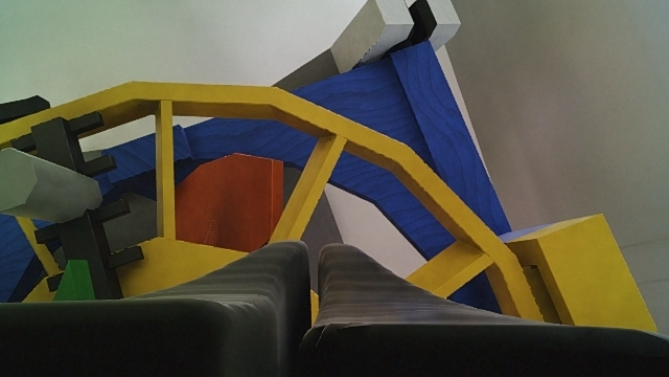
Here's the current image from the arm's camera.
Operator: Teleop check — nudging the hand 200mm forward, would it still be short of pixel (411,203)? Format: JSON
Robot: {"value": false}
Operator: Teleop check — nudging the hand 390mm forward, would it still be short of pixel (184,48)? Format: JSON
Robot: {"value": false}
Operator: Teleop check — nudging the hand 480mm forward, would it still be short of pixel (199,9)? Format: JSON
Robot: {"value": false}
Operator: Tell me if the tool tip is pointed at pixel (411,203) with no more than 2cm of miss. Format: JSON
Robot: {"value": false}
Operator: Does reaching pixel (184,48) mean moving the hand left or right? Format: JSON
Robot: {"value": "left"}
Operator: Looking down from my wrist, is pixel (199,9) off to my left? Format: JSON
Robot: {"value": true}
